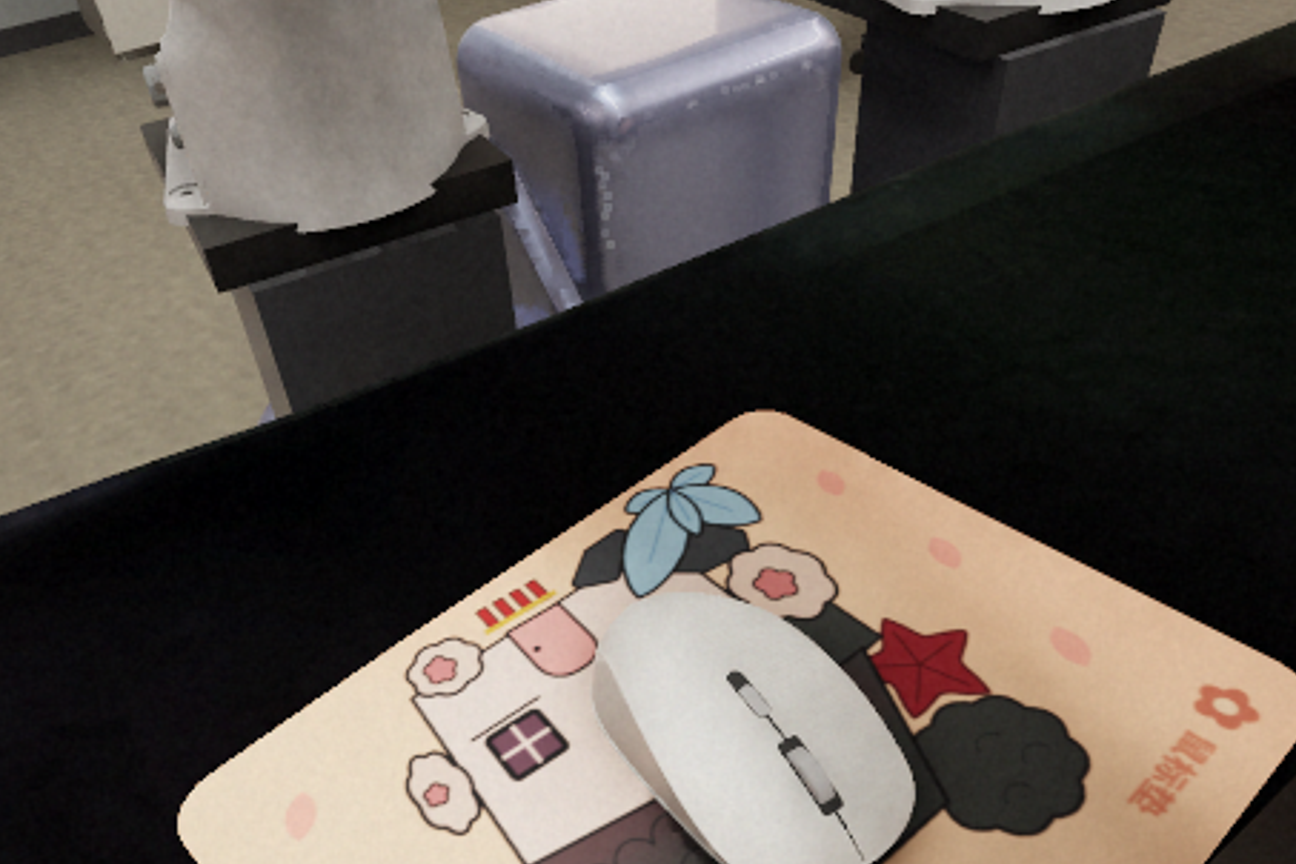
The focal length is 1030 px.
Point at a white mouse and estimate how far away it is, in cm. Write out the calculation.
Pixel: (719, 733)
Opposite edges: (624, 609), (874, 860)
Apparent span = √((874 - 624)² + (860 - 609)²) = 354 px
True span ≈ 9.6 cm
Distance = focal length × true span / apparent span = 1030 × 9.6 / 354 = 27.9 cm
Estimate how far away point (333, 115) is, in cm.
50.5
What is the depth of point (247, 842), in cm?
28.6
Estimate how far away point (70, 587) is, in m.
0.373
